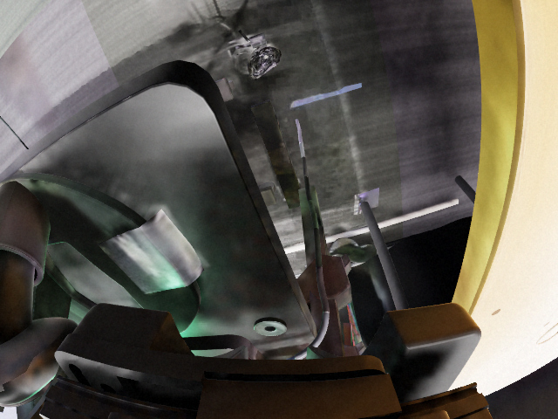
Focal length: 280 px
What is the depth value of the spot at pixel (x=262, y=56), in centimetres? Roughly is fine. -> 75 centimetres
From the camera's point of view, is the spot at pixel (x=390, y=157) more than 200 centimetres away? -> no
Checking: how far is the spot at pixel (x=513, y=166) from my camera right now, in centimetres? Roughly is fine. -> 8 centimetres
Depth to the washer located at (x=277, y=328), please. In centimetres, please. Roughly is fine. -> 16 centimetres
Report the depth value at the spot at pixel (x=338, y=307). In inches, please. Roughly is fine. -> 8 inches
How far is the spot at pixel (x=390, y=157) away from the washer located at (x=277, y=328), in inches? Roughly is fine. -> 39 inches
